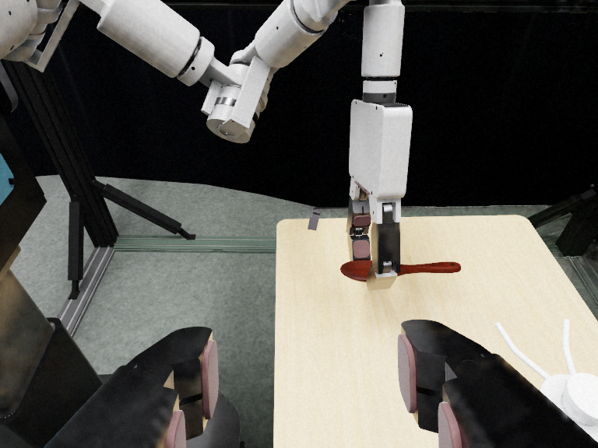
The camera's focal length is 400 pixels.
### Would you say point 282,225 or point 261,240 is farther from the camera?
point 261,240

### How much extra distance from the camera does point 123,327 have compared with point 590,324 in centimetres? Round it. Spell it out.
seventy-one centimetres

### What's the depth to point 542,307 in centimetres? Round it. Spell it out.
seventy-six centimetres

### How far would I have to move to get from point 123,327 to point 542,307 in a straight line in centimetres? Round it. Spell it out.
one hundred thirty-one centimetres

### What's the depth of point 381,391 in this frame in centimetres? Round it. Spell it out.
sixty-four centimetres

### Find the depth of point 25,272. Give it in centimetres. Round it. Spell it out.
one hundred sixty-three centimetres

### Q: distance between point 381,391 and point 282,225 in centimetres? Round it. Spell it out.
forty-three centimetres

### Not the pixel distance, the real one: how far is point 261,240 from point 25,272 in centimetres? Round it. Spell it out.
ninety-six centimetres

